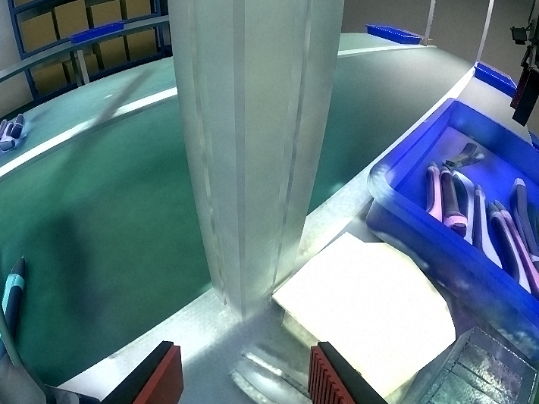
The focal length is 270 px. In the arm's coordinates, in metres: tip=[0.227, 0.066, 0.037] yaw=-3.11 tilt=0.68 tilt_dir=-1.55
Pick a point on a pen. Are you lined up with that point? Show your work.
Pen: pixel (509, 246)
Where the gripper would land if it went straight down: (246, 388)
Gap right in the image ≈ 0.307 m
Gap up in the image ≈ 0.087 m
Image right, in the arm's axes = (cos(yaw), sin(yaw)) = (cos(-3.11), sin(-3.11)) = (-1.000, -0.032)
Image up, in the arm's axes = (-sin(yaw), cos(yaw)) = (0.032, -1.000)
Move = gap right * image right + gap up * image up = 0.307 * (-1.000, -0.032) + 0.087 * (0.032, -1.000) = (-0.304, -0.097) m
Target = tip + move = (0.227, 0.066) + (-0.304, -0.097) = (-0.077, -0.031) m
Distance to move = sqrt((-0.304)^2 + (-0.097)^2) = 0.319 m
Lined up (within 0.02 m)? 0.319 >= 0.02, so no
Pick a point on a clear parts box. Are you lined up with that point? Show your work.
Clear parts box: pixel (462, 371)
Where the gripper would land if it went straight down: (246, 388)
Gap right in the image ≈ 0.166 m
Gap up in the image ≈ -0.020 m (as if seen from straight overhead; perspective puts the point's pixel above the landing spot)
Image right, in the arm's axes = (cos(yaw), sin(yaw)) = (cos(-3.11), sin(-3.11)) = (-1.000, -0.032)
Image up, in the arm's axes = (-sin(yaw), cos(yaw)) = (0.032, -1.000)
Move = gap right * image right + gap up * image up = 0.166 * (-1.000, -0.032) + (-0.020) * (0.032, -1.000) = (-0.167, 0.015) m
Target = tip + move = (0.227, 0.066) + (-0.167, 0.015) = (0.060, 0.081) m
Distance to move = sqrt((-0.167)^2 + 0.015^2) = 0.168 m
Lined up (within 0.02 m)? 0.168 >= 0.02, so no
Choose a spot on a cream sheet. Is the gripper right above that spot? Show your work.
Cream sheet: pixel (390, 311)
Where the gripper would land if it went straight down: (246, 388)
Gap right in the image ≈ 0.109 m
Gap up in the image ≈ 0.045 m
Image right, in the arm's axes = (cos(yaw), sin(yaw)) = (cos(-3.11), sin(-3.11)) = (-1.000, -0.032)
Image up, in the arm's axes = (-sin(yaw), cos(yaw)) = (0.032, -1.000)
Move = gap right * image right + gap up * image up = 0.109 * (-1.000, -0.032) + 0.045 * (0.032, -1.000) = (-0.108, -0.048) m
Target = tip + move = (0.227, 0.066) + (-0.108, -0.048) = (0.119, 0.018) m
Distance to move = sqrt((-0.108)^2 + (-0.048)^2) = 0.118 m
Lined up (within 0.02 m)? 0.118 >= 0.02, so no
